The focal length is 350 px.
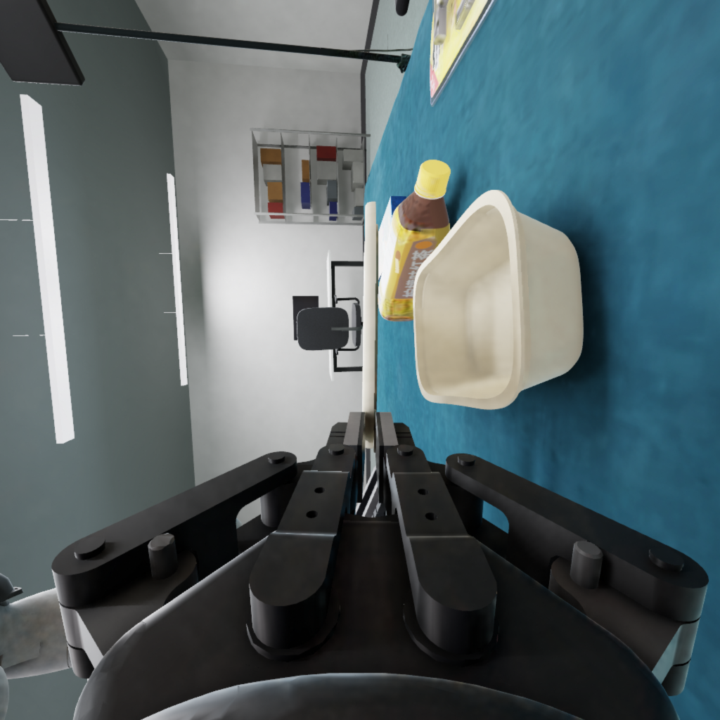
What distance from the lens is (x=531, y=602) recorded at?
59 millimetres

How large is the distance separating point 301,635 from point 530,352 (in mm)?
164

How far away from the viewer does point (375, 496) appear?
0.676 feet

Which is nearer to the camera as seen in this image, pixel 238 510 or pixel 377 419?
pixel 238 510

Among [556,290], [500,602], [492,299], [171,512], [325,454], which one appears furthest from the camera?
[492,299]

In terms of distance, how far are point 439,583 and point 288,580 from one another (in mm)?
23

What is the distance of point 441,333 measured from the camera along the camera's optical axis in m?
0.35

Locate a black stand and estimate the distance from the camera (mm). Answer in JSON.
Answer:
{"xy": [40, 51], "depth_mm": 956}

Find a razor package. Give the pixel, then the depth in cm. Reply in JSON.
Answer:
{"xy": [452, 17], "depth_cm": 35.8}

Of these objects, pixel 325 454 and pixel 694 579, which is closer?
pixel 694 579

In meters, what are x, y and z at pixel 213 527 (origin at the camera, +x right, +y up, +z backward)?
(-0.036, -0.041, -0.085)

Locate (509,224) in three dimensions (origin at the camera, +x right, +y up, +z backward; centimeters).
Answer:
(7.6, 6.9, -17.8)

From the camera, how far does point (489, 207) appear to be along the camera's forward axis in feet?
0.68

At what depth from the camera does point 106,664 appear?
0.165 ft

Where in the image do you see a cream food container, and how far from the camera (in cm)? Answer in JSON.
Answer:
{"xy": [508, 329], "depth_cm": 27.3}

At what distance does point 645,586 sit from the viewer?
65 mm

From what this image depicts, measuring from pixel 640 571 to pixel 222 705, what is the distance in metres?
0.08

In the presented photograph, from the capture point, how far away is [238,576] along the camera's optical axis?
65 mm

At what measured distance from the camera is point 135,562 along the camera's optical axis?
0.07m
